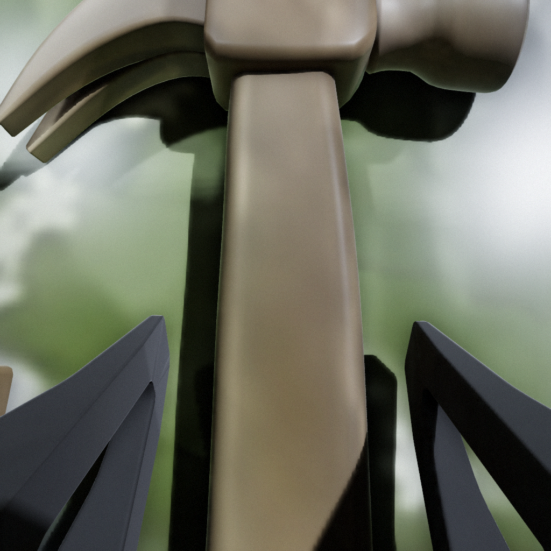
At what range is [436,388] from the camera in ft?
0.32

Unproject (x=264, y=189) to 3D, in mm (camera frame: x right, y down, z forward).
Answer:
(-2, -18, 112)

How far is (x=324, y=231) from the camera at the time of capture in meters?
0.11

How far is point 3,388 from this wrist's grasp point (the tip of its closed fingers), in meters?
0.07

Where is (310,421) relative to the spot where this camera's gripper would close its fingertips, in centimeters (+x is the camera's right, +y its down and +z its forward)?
(0.4, 1.4, -1.7)

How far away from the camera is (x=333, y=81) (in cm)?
11.8

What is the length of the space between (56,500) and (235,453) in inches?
1.66

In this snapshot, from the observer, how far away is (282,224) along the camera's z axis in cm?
11.0

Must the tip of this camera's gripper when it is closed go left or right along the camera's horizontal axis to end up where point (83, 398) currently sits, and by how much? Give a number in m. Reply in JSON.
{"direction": "left", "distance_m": 0.030}

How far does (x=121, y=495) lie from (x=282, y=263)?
0.05m

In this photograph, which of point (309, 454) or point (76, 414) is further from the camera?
point (309, 454)

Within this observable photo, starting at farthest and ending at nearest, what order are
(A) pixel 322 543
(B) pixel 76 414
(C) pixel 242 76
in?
(C) pixel 242 76 > (A) pixel 322 543 > (B) pixel 76 414

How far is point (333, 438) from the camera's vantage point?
0.10 m

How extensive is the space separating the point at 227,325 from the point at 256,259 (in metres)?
0.01

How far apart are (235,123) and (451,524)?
0.09m

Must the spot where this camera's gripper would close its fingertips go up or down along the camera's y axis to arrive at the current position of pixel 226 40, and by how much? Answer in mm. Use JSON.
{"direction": "up", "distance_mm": 65}

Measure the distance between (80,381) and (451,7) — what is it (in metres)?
0.11

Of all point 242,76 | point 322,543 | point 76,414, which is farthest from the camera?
point 242,76

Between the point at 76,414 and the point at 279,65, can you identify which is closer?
the point at 76,414

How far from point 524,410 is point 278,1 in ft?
0.31

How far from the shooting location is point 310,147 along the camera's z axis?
11.2 centimetres

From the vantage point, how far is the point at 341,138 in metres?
0.12

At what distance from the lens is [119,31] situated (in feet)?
0.38

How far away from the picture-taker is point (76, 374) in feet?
0.27

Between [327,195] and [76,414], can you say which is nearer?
[76,414]

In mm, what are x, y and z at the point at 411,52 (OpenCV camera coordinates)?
(32, -52, 122)

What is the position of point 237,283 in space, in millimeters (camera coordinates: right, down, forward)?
(-8, 2, 108)
